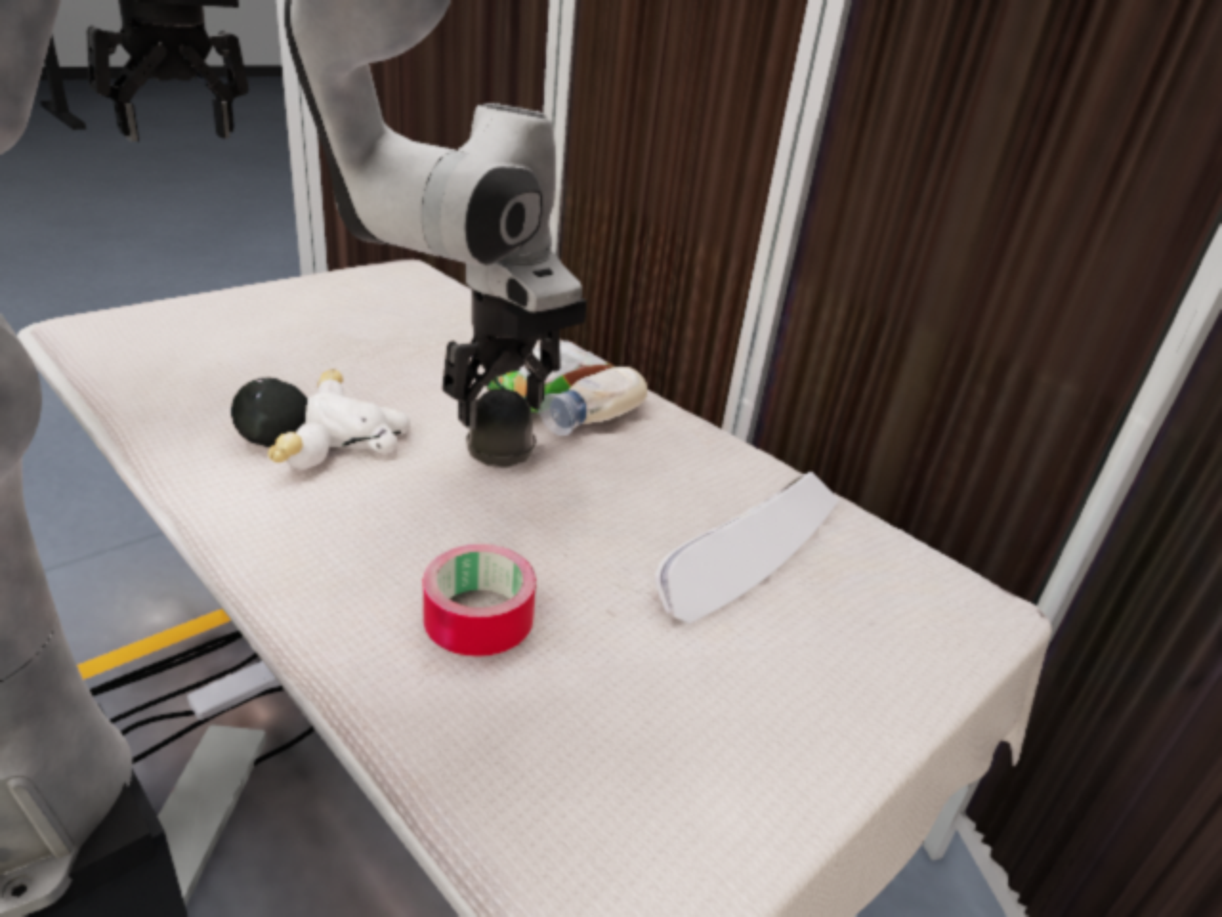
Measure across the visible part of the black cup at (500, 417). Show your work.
Actual size ≈ 8.1 cm
Opposite edges: (500, 388), (500, 456)
Size in the image = 456 − 388 = 68 px
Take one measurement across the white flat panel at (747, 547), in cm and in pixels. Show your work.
Actual size ≈ 6.9 cm
Opposite edges: (731, 519), (765, 578)
Size in the image = √((765 − 731)² + (578 − 519)²) = 68 px
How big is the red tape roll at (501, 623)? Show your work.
Actual size ≈ 9.5 cm
Opposite edges: (422, 600), (534, 600)
Size in the image = 534 − 422 = 112 px
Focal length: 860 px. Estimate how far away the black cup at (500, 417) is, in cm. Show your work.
Distance from the camera = focal length × actual size ÷ size in the image = 860 × 8.1 ÷ 68 = 102.4 cm
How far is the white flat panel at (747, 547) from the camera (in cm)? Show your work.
Distance from the camera = focal length × actual size ÷ size in the image = 860 × 6.9 ÷ 68 = 87.3 cm
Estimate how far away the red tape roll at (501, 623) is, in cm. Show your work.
Distance from the camera = focal length × actual size ÷ size in the image = 860 × 9.5 ÷ 112 = 72.9 cm
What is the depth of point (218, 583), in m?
0.783
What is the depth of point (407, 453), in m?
1.000
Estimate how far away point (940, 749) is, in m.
0.712
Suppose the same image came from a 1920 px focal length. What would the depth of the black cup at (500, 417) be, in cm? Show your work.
Distance from the camera = focal length × actual size ÷ size in the image = 1920 × 8.1 ÷ 68 = 228.7 cm
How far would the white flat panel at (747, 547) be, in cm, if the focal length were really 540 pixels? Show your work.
Distance from the camera = focal length × actual size ÷ size in the image = 540 × 6.9 ÷ 68 = 54.8 cm
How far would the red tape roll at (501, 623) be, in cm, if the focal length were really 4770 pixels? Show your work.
Distance from the camera = focal length × actual size ÷ size in the image = 4770 × 9.5 ÷ 112 = 404.6 cm
